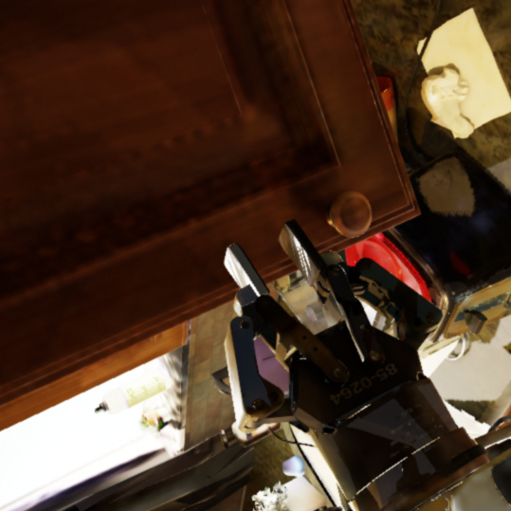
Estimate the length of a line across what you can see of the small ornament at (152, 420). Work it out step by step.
Physical size ≈ 8.6 cm
Opposite edges: (142, 430), (165, 409)
Size in pixels = sqrt((165 - 142)^2 + (430 - 409)^2) = 31 px
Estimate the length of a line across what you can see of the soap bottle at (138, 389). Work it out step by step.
Physical size ≈ 20.7 cm
Opposite edges: (94, 412), (168, 375)
Size in pixels = sqrt((168 - 94)^2 + (412 - 375)^2) = 83 px
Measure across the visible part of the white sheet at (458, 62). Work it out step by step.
Physical size ≈ 15.6 cm
Opposite edges: (442, 24), (485, 122)
Size in pixels = sqrt((485 - 442)^2 + (122 - 24)^2) = 107 px
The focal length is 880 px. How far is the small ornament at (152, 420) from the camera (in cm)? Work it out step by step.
Depth = focal length * physical size / size in pixels = 880 * 8.6 / 31 = 244.1 cm
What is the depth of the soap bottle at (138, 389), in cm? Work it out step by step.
Depth = focal length * physical size / size in pixels = 880 * 20.7 / 83 = 219.5 cm
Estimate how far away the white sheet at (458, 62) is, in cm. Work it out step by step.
Depth = focal length * physical size / size in pixels = 880 * 15.6 / 107 = 128.3 cm
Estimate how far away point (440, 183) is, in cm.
132.2
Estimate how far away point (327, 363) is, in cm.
48.0
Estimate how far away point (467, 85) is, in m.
1.297
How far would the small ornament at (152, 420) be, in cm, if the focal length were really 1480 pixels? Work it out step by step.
Depth = focal length * physical size / size in pixels = 1480 * 8.6 / 31 = 410.6 cm
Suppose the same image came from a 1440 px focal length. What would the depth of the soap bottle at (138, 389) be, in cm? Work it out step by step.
Depth = focal length * physical size / size in pixels = 1440 * 20.7 / 83 = 359.1 cm
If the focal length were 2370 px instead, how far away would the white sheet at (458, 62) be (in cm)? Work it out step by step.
Depth = focal length * physical size / size in pixels = 2370 * 15.6 / 107 = 345.5 cm
